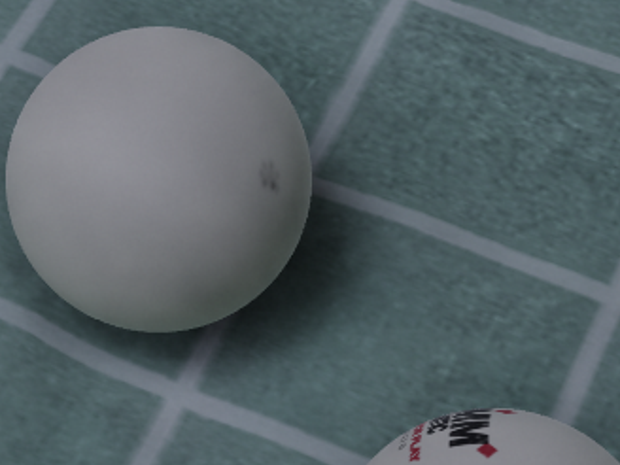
range to the spot at [418, 214]: 333 mm
the spot at [422, 65] camera range: 350 mm
measured distance the spot at [422, 65] to the spot at [585, 422]: 64 mm
the spot at [585, 422] distance to camera: 316 mm
the spot at [195, 101] camera depth: 294 mm
